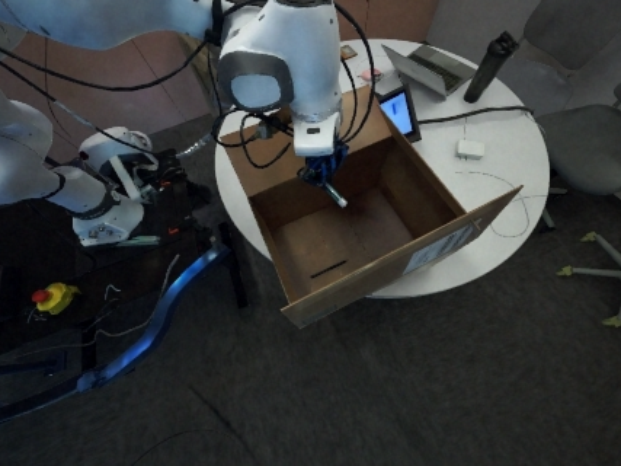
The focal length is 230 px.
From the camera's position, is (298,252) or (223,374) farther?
(223,374)

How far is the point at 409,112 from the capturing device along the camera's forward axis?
3.006 ft

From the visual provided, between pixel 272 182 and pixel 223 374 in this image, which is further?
pixel 223 374

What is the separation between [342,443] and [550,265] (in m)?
1.599

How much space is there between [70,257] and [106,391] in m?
1.021

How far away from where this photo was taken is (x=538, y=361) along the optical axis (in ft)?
4.169

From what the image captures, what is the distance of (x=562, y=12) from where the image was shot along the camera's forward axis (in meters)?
1.286

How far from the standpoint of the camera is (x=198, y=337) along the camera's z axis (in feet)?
4.667

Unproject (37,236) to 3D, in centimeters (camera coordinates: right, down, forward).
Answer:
(-106.2, 1.3, 88.3)

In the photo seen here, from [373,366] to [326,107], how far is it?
1.375 meters

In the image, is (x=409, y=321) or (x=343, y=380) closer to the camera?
(x=343, y=380)

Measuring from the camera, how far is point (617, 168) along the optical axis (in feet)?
3.507

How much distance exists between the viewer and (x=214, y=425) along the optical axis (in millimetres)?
1246

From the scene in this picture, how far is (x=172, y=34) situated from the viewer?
5.214ft

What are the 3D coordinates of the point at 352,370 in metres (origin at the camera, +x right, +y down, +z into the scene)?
(0.234, 0.768, 1.306)

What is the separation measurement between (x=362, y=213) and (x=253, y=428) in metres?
1.272

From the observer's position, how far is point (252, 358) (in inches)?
53.49

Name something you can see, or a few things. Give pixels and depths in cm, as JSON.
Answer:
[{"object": "stop button", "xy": [57, 297], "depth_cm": 71.0}, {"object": "white power adapter", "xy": [467, 147], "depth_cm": 92.2}, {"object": "silver laptop", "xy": [455, 74], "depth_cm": 110.1}]
